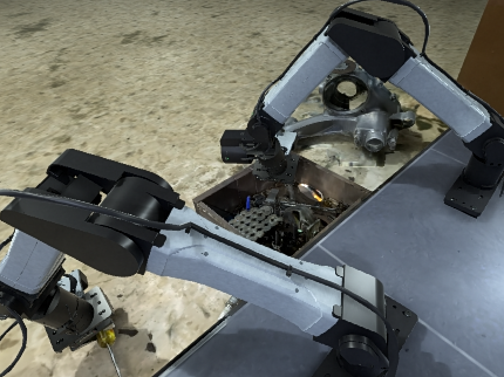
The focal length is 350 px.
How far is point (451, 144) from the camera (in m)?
0.832
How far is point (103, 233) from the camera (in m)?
0.299
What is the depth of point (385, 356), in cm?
38.6
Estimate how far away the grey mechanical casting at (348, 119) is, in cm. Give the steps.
Actual size ≈ 25.2 cm
Opposite edges: (318, 92), (380, 148)
Size in pixels = √((380 - 318)² + (148 - 92)²) = 84 px
Distance from the camera = focal length · actual size / size in pixels = 350 · 25.2 / 84 = 105.0 cm
